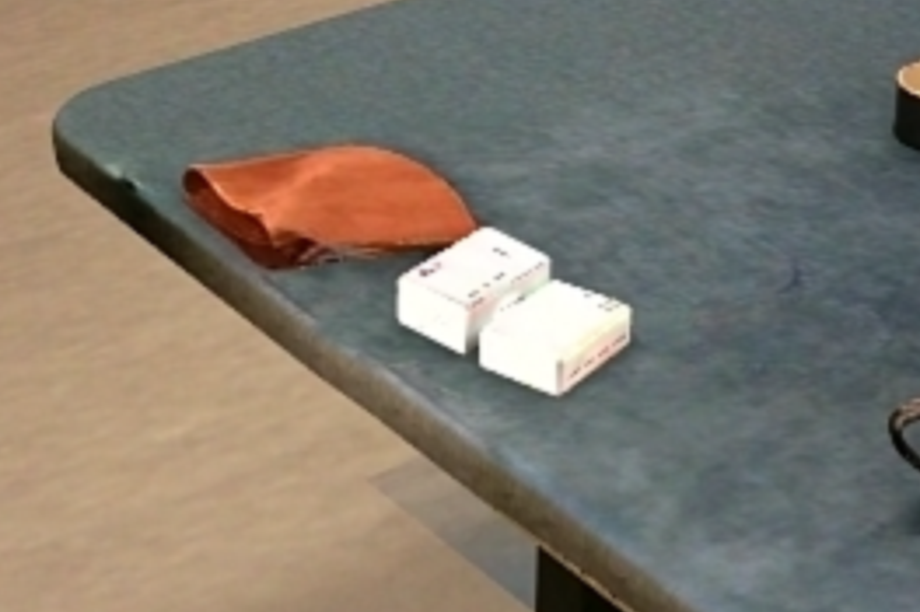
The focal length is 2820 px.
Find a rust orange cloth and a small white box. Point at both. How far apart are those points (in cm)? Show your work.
Rust orange cloth: at (362, 204), depth ≈ 162.6 cm
Small white box: at (543, 351), depth ≈ 147.4 cm
Difference in the image plane ≈ 12.3 cm
Depth difference = 162.6 - 147.4 = 15.2 cm
Straight-line distance = √(difference in the image plane² + depth difference²) = √(12.3² + 15.2²) = 19.6 cm
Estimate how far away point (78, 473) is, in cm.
275.6
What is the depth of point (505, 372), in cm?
149.4
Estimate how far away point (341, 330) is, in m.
1.541
